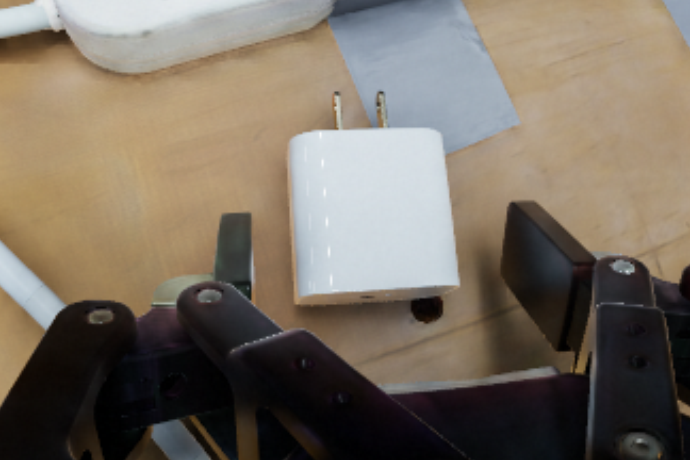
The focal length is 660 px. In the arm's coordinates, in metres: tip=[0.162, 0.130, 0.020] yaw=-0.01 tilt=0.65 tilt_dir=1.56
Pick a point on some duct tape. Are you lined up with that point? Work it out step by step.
Duct tape: at (426, 28)
Going straight down, the gripper lands at: (362, 249)
Gap right in the image ≈ 0.027 m
Gap up in the image ≈ 0.071 m
Image right, in the arm's axes = (cos(yaw), sin(yaw)) = (cos(-0.01), sin(-0.01)) = (1.000, -0.010)
Image up, in the arm's axes = (-sin(yaw), cos(yaw)) = (0.010, 1.000)
Move = gap right · image right + gap up · image up = 0.027 · (1.000, -0.010) + 0.071 · (0.010, 1.000) = (0.028, 0.071) m
Target = tip + move = (0.162, 0.130) + (0.028, 0.071) = (0.190, 0.201) m
Distance to move = √(0.028² + 0.071²) = 0.076 m
Lined up (within 0.02 m)? 0.076 ≥ 0.02, so no
